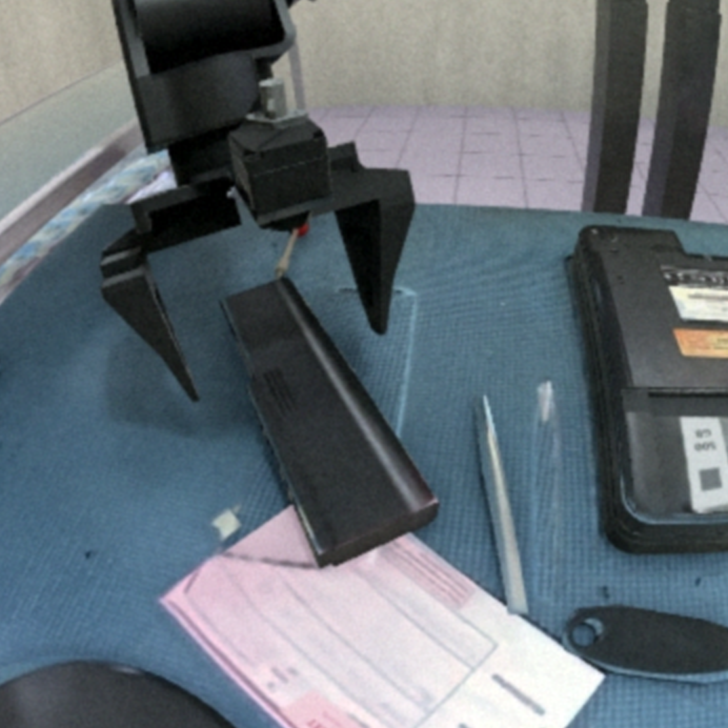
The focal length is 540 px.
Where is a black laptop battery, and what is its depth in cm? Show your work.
Pixel: (289, 371)
Edge pixels: (265, 438), (369, 393)
Apparent span = sqrt((369 - 265)^2 + (438 - 393)^2) = 113 px
True span: about 5.9 cm
Depth = focal length * true span / apparent span = 540 * 5.9 / 113 = 28.2 cm
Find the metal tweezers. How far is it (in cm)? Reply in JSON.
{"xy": [508, 558], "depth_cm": 20.9}
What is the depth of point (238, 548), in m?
0.230
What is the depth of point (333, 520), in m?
0.220
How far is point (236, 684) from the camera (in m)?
0.176
